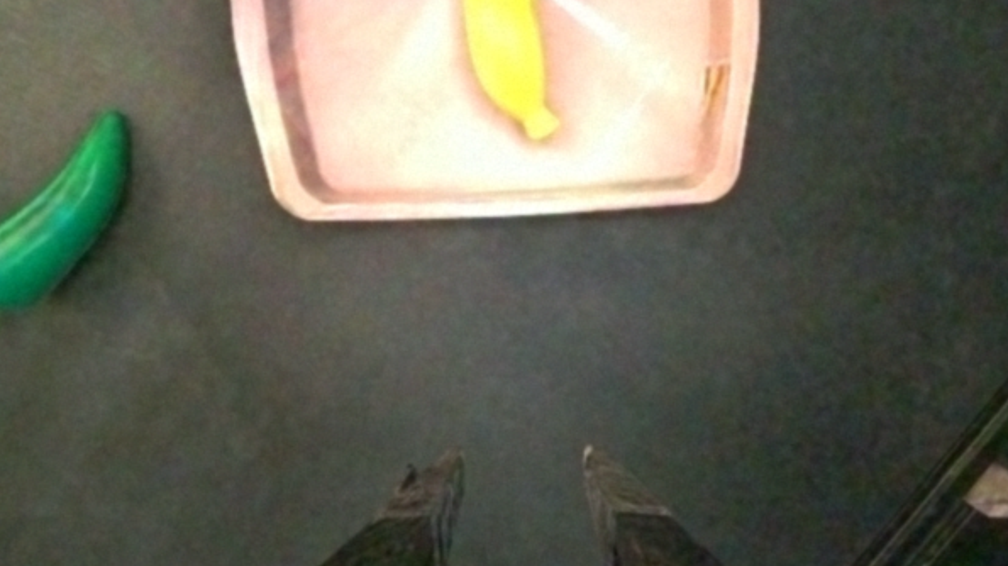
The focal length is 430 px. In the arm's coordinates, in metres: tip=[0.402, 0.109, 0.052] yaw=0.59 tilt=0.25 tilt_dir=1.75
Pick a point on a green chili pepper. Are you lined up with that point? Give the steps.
Green chili pepper: pixel (58, 234)
Where the gripper would land: (501, 330)
Gap right in the picture ≈ -0.178 m
Gap up in the picture ≈ 0.056 m
Picture right, in the arm's axes = (cos(yaw), sin(yaw)) = (cos(0.59), sin(0.59)) = (0.831, 0.556)
Picture up, in the arm's axes = (-sin(yaw), cos(yaw)) = (-0.556, 0.831)
Move = gap right × picture right + gap up × picture up = -0.178 × (0.831, 0.556) + 0.056 × (-0.556, 0.831) = (-0.179, -0.052) m
New position = tip + move = (0.402, 0.109) + (-0.179, -0.052) = (0.223, 0.057) m
Distance to move = √((-0.179)² + (-0.052)²) = 0.186 m
Lined up (within 0.02 m)? 0.186 ≥ 0.02, so no
